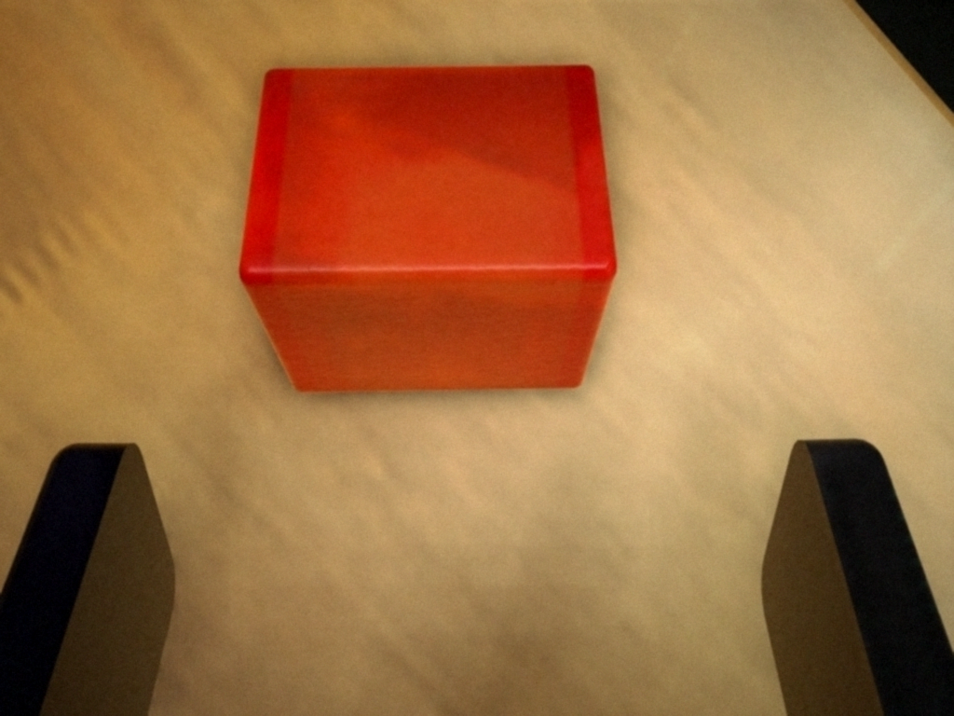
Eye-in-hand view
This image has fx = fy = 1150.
Q: How far to the side of the end effector does the spot at <852, 261> lie? I need it in millimeters.
A: right 52
Q: would 43 millimeters of forward travel leave the gripper short of the red block
Write 1 for yes and 0 for no.
A: 0
Q: Quick one: is the spot at <42, 239> leftward of the tool tip? Write 1 for yes and 0 for no.
A: 1
Q: Which way to the spot at <889, 310> from the tool tip, left or right?
A: right
Q: If the hand keeps moving straight where it points, how far until the fingertips are level with the spot at <42, 239>? I need it in millimeters. Just the number.
A: 53
Q: What is the depth gap between the gripper fingertips and the spot at <852, 261>, along the approach direction only? I need it in millimeters. Just the number.
A: 52
